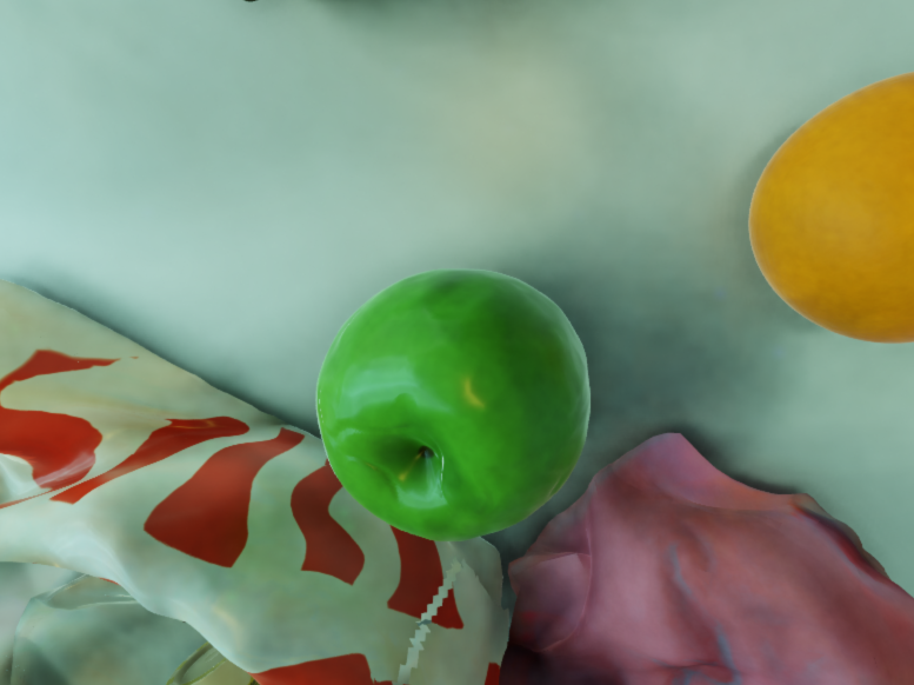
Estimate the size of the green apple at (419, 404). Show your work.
True span ≈ 7.0 cm
Endpoints: (316, 404), (590, 404)
Span in the image = 590 - 316 = 274 px
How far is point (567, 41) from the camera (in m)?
0.152
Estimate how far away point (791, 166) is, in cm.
13.0
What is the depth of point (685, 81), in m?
0.156
